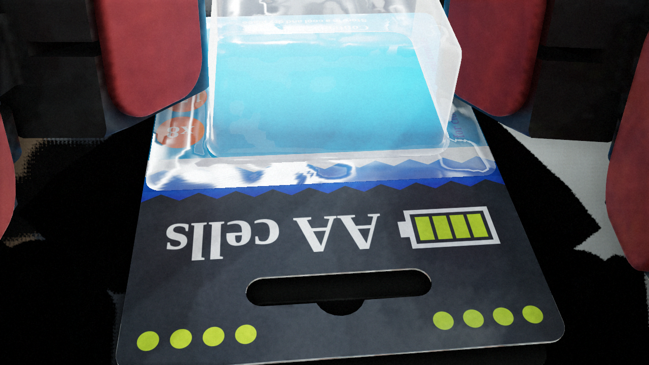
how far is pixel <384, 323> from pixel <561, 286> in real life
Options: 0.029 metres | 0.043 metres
0.043 metres
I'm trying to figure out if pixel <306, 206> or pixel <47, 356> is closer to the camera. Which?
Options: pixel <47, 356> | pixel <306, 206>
pixel <47, 356>
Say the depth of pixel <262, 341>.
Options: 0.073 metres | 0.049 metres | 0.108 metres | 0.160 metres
0.108 metres
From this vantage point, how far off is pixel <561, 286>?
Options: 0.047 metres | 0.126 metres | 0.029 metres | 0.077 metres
0.126 metres
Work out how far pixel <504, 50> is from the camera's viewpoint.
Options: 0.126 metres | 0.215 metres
0.126 metres
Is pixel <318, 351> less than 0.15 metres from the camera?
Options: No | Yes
Yes
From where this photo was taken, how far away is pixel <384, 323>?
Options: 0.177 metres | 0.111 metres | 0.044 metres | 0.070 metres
0.111 metres
